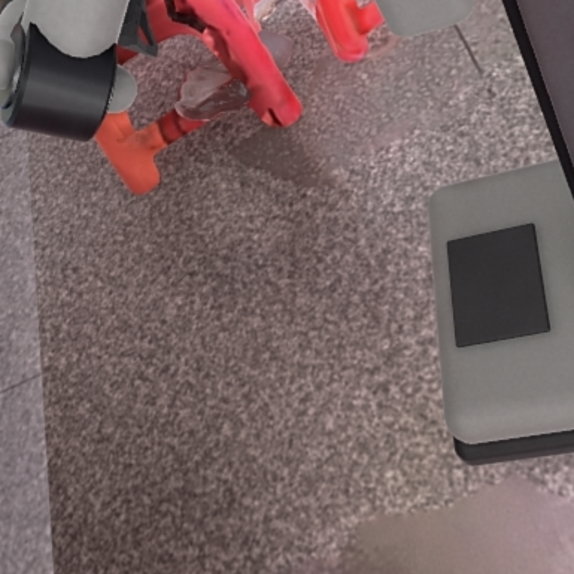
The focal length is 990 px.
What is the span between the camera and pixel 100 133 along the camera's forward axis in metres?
2.213

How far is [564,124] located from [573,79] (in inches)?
3.14

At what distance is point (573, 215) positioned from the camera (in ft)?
5.259

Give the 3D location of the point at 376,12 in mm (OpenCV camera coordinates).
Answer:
(199, -609, 2159)

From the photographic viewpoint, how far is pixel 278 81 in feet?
7.161

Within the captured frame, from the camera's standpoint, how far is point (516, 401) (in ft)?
4.916

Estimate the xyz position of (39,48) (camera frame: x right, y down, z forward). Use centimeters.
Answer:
(-16.9, -16.2, 66.3)

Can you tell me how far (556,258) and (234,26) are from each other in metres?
0.881

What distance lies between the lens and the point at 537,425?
149.6 centimetres

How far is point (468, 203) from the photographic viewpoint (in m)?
1.698

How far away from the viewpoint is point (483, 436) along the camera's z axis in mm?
1530

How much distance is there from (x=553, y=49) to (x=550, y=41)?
15 millimetres

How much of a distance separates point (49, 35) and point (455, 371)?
103.9 centimetres

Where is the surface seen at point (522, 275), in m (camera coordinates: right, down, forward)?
(0.377, -0.019, 1.583)

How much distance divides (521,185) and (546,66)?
60.0cm

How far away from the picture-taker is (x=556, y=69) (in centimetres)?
108.9

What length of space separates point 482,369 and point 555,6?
68.1 cm

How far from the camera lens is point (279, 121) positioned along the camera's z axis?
224.0 cm
